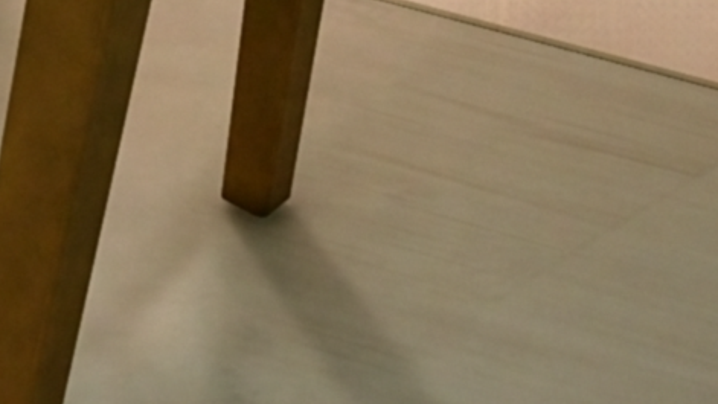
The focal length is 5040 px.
The distance between the lens and the chair at pixel x=60, y=57 is 3.9 feet.
The point at x=683, y=137 appears at a camera distance of 5.6 feet.
The point at x=270, y=46 has a depth from the camera of 5.2 feet.
